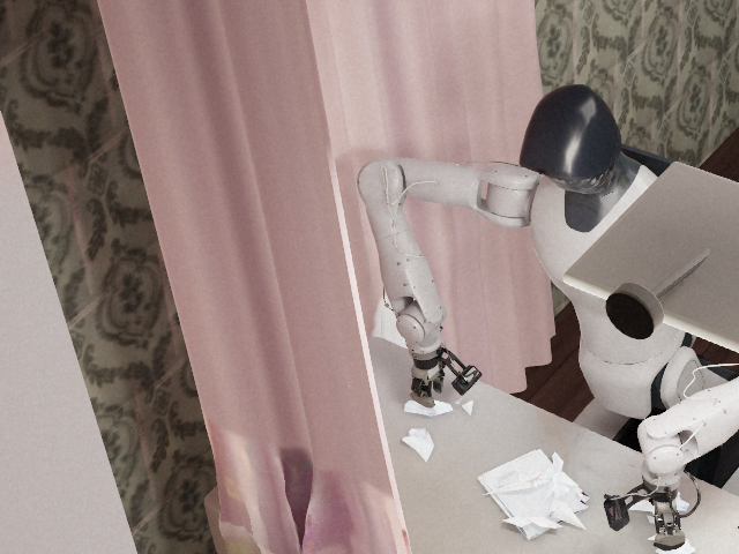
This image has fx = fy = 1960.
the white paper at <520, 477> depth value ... 427 cm
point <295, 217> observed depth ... 343 cm
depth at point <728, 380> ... 469 cm
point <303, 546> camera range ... 397 cm
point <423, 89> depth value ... 462 cm
